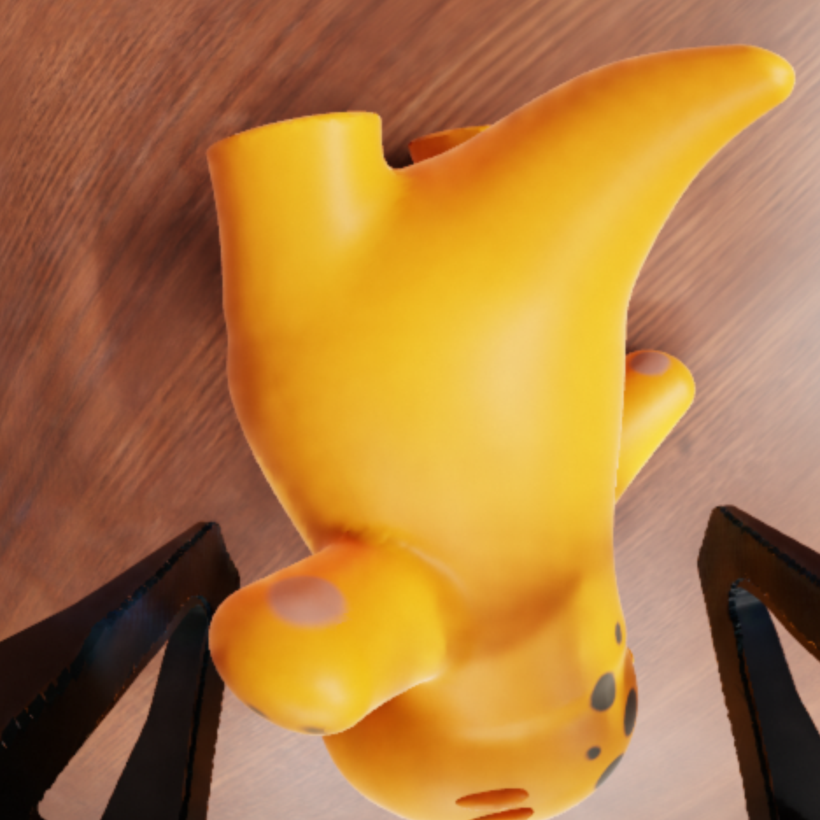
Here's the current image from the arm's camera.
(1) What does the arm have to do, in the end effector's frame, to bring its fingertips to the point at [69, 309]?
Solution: left by 9.3 centimeters, up by 3.1 centimeters, forward by 4.3 centimeters
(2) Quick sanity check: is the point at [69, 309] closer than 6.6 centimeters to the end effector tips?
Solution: no
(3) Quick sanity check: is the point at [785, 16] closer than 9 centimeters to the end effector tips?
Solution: no
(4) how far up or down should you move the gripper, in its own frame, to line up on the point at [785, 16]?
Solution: up by 9.4 centimeters
